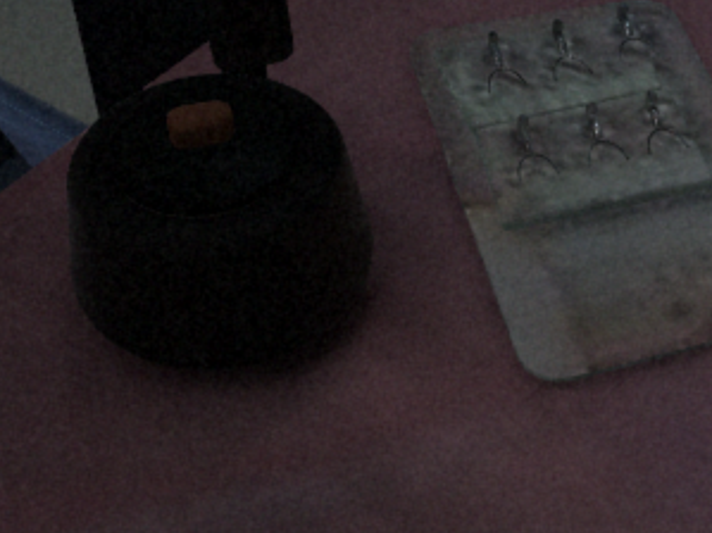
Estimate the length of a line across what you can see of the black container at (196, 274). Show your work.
Actual size ≈ 9.4 cm
Edges: (71, 267), (356, 177)
Size in pixels = sqrt((356 - 71)^2 + (267 - 177)^2) = 299 px
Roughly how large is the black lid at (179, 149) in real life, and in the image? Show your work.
Actual size ≈ 5.9 cm
Edges: (109, 149), (299, 149)
Size in pixels = 299 - 109 = 190 px
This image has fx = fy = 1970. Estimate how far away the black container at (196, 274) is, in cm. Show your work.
Distance from the camera = focal length * actual size / size in pixels = 1970 * 9.4 / 299 = 61.9 cm
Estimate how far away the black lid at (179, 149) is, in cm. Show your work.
Distance from the camera = focal length * actual size / size in pixels = 1970 * 5.9 / 190 = 61.2 cm
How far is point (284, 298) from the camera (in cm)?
61.3
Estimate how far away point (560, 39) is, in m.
0.732
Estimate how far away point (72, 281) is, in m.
0.639
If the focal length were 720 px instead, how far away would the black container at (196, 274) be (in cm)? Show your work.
Distance from the camera = focal length * actual size / size in pixels = 720 * 9.4 / 299 = 22.6 cm
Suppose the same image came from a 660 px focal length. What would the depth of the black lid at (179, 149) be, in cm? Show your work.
Distance from the camera = focal length * actual size / size in pixels = 660 * 5.9 / 190 = 20.5 cm
